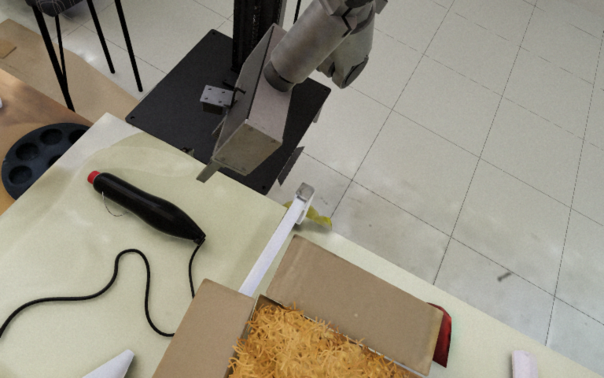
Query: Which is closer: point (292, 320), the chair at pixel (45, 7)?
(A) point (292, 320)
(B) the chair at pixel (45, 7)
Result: A
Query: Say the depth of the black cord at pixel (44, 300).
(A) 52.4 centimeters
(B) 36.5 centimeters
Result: A
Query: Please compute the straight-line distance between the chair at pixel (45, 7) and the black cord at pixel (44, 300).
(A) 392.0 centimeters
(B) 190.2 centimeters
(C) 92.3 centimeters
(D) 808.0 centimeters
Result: C
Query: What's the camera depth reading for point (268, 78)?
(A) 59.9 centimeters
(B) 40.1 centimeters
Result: B
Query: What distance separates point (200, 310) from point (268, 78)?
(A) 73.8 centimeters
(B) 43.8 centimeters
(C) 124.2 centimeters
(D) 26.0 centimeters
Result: D
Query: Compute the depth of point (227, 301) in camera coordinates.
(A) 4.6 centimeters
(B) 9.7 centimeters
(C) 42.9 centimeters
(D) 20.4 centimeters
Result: C
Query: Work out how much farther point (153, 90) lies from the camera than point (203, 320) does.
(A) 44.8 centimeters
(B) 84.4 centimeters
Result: B
